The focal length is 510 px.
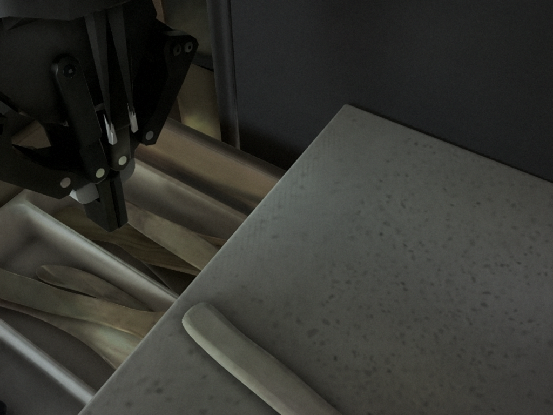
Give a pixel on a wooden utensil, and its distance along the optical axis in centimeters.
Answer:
(182, 242), 43.0 centimeters

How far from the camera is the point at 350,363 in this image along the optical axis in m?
0.258

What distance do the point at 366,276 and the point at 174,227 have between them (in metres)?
0.203

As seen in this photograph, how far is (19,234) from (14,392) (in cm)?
15.1

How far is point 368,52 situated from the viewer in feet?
1.171

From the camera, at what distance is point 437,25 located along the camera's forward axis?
0.315 m

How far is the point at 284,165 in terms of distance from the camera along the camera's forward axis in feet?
1.631

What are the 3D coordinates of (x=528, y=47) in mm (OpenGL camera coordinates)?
(146, 92, -293)

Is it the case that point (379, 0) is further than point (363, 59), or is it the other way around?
point (363, 59)

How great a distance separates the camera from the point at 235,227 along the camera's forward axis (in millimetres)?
470

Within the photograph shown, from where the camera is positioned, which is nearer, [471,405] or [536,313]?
[471,405]

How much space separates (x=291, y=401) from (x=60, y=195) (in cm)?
14.2

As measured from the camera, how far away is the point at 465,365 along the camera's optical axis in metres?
0.258

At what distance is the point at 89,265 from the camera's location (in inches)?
18.45

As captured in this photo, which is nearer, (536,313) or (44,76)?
(44,76)

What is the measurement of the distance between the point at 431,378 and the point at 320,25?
0.248 m

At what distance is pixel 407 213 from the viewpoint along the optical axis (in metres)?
0.322

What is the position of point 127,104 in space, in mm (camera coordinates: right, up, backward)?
(-67, 46, -228)
